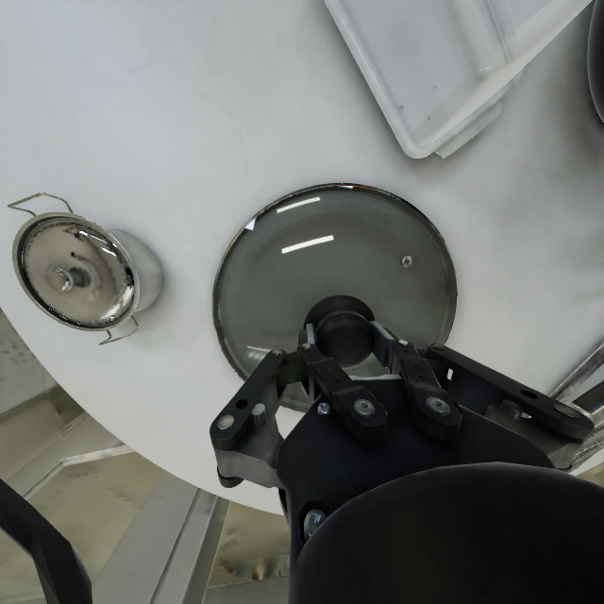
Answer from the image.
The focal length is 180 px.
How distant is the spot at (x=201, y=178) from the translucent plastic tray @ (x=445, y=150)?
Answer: 212 mm
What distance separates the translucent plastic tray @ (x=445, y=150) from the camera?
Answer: 151 mm
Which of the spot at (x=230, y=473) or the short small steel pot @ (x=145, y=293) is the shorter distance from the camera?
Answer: The spot at (x=230, y=473)
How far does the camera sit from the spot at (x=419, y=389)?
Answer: 71 mm
